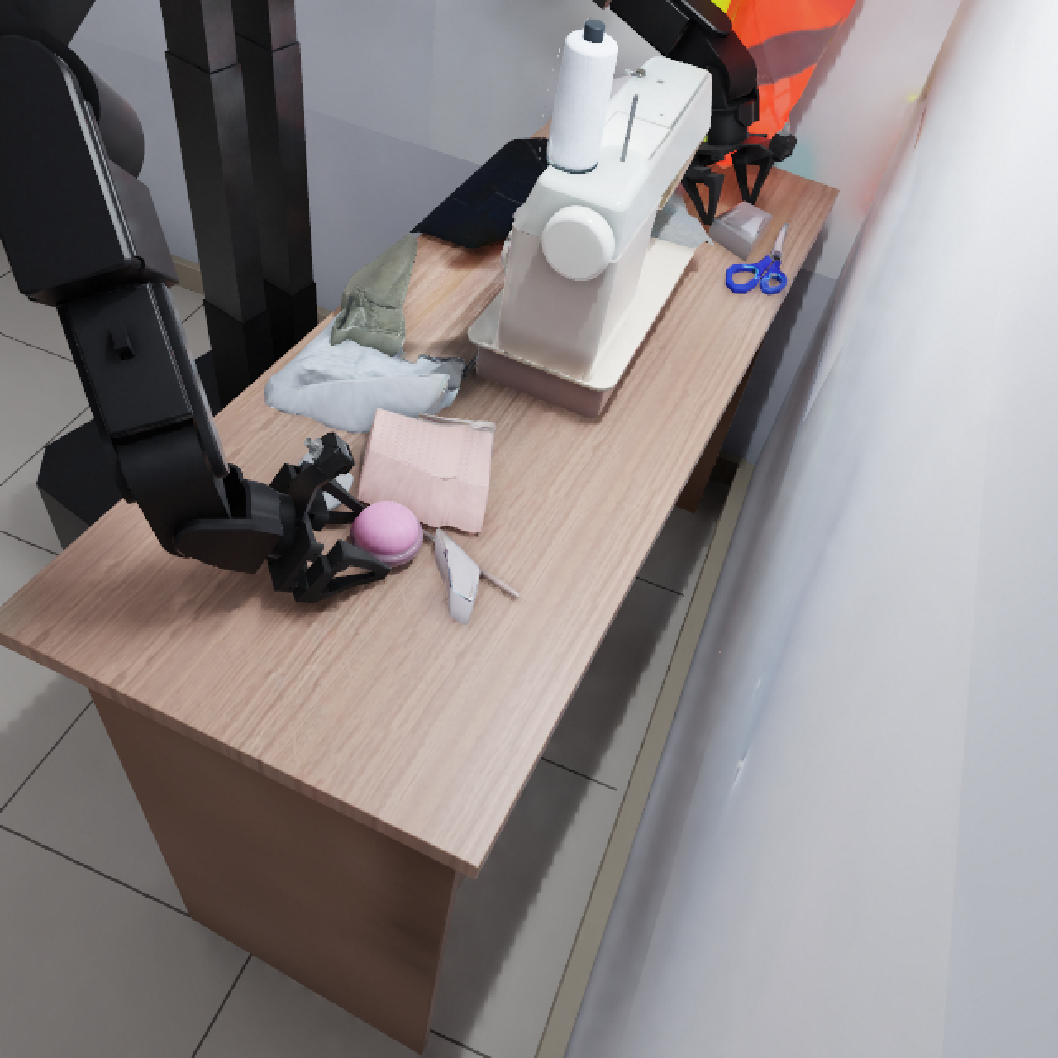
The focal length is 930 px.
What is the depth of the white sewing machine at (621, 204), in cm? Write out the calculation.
Real size ≈ 41.4 cm
Endpoints: (518, 391), (698, 67)
Size in the image = √((698 - 518)² + (391 - 67)²) = 371 px
Distance from the camera = focal length × real size / size in the image = 930 × 41.4 / 371 = 103.8 cm
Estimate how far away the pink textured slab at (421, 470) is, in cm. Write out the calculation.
Real size ≈ 12.7 cm
Endpoints: (364, 459), (489, 483)
Size in the image = √((489 - 364)² + (483 - 459)²) = 127 px
Distance from the camera = focal length × real size / size in the image = 930 × 12.7 / 127 = 93.0 cm
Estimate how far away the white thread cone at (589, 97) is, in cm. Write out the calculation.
Real size ≈ 4.6 cm
Endpoints: (557, 92), (608, 101)
Size in the image = √((608 - 557)² + (101 - 92)²) = 52 px
Distance from the camera = focal length × real size / size in the image = 930 × 4.6 / 52 = 82.3 cm
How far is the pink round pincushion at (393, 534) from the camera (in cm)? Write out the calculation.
Real size ≈ 6.5 cm
Endpoints: (358, 514), (419, 549)
Size in the image = √((419 - 358)² + (549 - 514)²) = 70 px
Distance from the camera = focal length × real size / size in the image = 930 × 6.5 / 70 = 86.4 cm
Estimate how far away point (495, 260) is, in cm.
122.3
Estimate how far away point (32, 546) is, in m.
1.727
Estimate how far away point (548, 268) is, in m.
0.916
